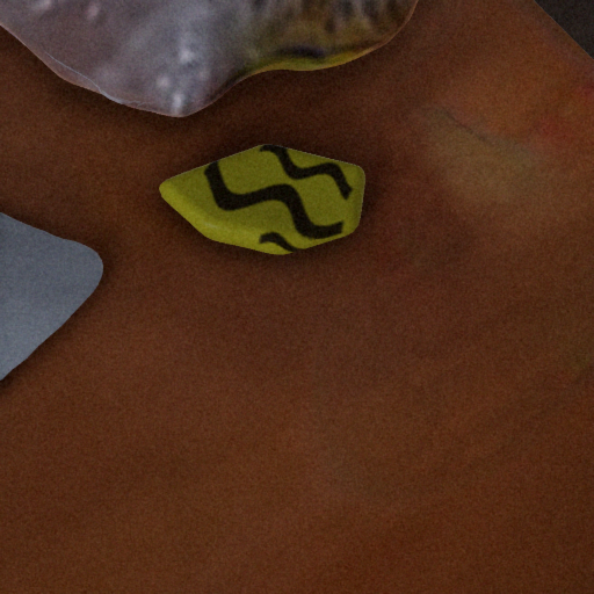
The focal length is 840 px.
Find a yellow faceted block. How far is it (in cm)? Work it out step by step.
Pixel: (246, 198)
Edge pixels: (174, 176), (359, 219)
Apparent size = sqrt((359 - 174)**2 + (219 - 176)**2) = 190 px
Actual size ~ 7.0 cm
Depth = focal length * actual size / apparent size = 840 * 7.0 / 190 = 30.9 cm
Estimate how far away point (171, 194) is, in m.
0.305
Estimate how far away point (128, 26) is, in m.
0.311
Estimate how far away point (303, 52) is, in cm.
32.4
